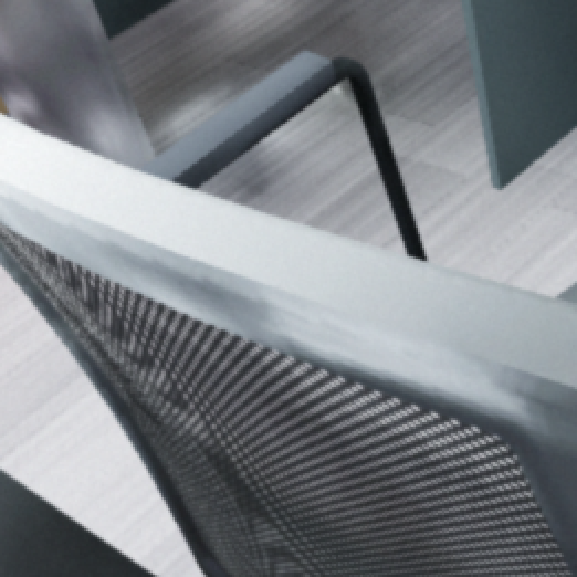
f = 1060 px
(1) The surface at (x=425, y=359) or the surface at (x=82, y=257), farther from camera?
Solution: the surface at (x=82, y=257)
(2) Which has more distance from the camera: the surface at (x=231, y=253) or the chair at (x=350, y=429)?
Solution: the chair at (x=350, y=429)
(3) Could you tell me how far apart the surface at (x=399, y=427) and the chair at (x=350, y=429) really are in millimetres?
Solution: 31 millimetres
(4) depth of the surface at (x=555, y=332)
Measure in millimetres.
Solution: 225 millimetres
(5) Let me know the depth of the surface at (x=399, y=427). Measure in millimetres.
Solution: 306 millimetres
